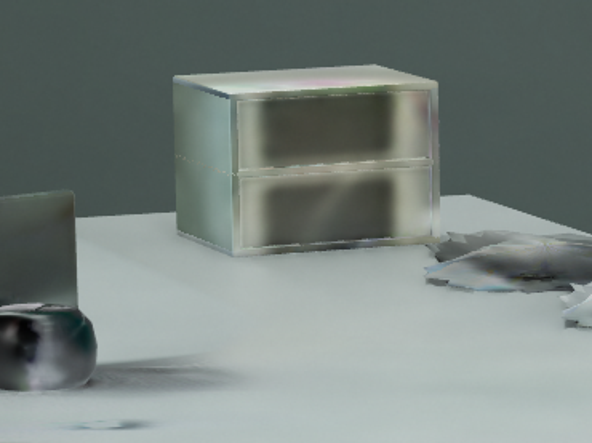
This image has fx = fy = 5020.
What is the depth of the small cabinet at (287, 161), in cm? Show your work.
Physical size ≈ 30.1 cm
Edge pixels: (174, 168), (438, 153)
Apparent size = √((438 − 174)² + (168 − 153)²) = 264 px
Depth = focal length × physical size ÷ apparent size = 5020 × 30.1 ÷ 264 = 572.4 cm
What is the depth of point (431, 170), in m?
5.470
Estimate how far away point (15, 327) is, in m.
4.576
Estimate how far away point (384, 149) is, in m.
5.450
